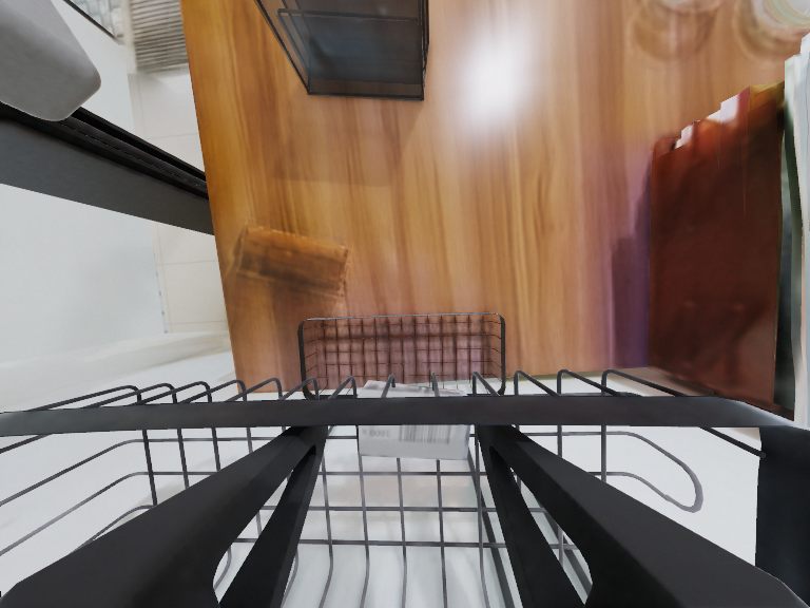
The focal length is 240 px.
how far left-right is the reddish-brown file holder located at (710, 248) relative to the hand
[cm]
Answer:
right 35.8 cm
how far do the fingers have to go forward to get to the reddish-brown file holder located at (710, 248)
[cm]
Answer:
19.5 cm
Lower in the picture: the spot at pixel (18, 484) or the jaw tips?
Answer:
the spot at pixel (18, 484)
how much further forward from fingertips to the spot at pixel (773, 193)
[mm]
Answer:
159 mm
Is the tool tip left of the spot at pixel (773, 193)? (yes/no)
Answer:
yes
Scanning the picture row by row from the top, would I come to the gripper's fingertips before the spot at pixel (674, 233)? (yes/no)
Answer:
no
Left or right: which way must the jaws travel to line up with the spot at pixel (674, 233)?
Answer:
right
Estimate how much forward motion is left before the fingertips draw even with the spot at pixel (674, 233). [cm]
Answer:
23.8 cm
